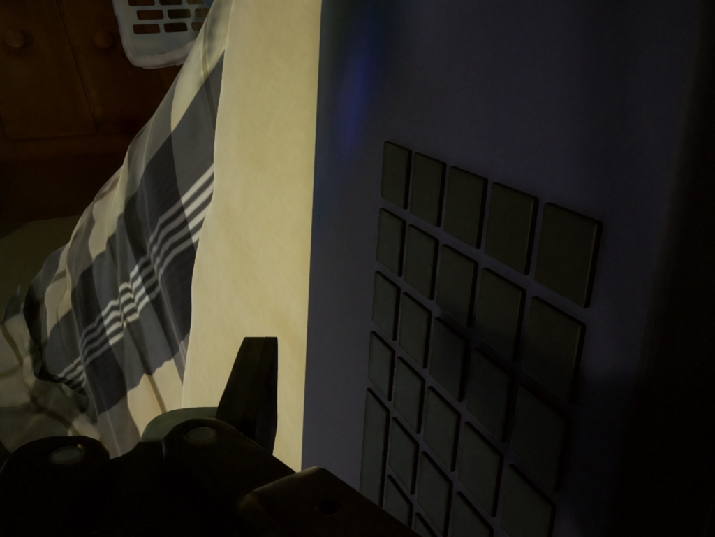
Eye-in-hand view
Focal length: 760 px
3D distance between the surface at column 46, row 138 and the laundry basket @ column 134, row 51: 28.3 centimetres
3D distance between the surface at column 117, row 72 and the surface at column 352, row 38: 180.9 centimetres
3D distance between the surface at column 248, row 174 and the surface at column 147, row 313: 44.3 centimetres
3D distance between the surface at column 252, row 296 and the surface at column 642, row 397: 23.6 centimetres
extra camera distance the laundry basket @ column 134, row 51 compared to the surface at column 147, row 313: 102.0 centimetres
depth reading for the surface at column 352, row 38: 23.1 centimetres
